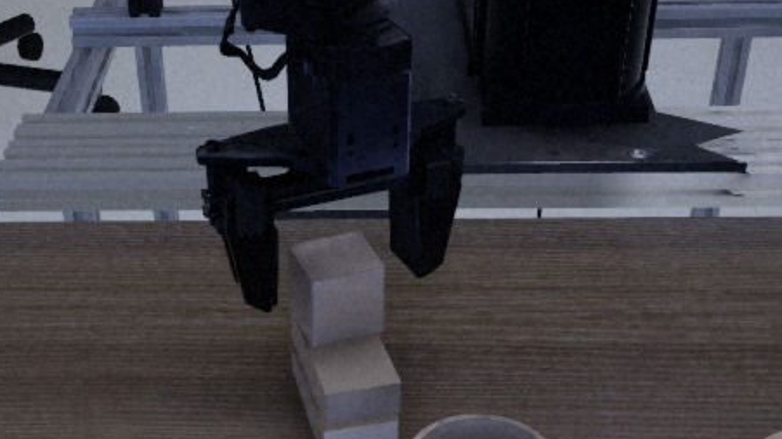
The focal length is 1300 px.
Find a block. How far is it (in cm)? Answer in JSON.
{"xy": [333, 304], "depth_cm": 49.4}
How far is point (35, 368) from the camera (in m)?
0.55
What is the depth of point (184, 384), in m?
0.54
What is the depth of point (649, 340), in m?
0.55
